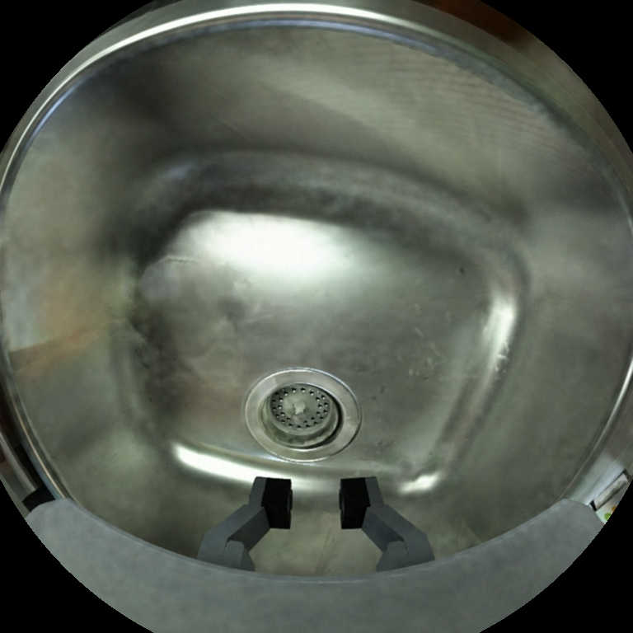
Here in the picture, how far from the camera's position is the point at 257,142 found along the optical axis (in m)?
0.129

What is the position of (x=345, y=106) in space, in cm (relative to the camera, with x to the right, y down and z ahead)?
(1.3, -9.5, 8.2)

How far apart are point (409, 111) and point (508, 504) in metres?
0.306

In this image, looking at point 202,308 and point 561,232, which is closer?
point 561,232

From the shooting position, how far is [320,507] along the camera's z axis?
0.730 ft

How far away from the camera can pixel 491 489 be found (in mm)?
160

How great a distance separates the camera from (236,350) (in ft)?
0.699

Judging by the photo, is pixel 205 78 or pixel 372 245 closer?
pixel 205 78

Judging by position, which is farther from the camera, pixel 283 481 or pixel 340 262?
pixel 340 262

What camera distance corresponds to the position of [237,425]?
23.1cm

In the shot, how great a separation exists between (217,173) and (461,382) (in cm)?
30.6

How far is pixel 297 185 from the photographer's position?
173 millimetres

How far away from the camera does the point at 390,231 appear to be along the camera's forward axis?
0.626ft

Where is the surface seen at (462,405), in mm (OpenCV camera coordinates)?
(161, 97, 224)

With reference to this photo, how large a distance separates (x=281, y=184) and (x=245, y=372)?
16.7cm

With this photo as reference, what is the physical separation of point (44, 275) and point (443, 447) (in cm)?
41.4

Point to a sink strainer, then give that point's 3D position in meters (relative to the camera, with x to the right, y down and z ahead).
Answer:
(308, 425), at (-0.009, 0.124, 0.260)

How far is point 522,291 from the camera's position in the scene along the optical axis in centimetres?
17.9
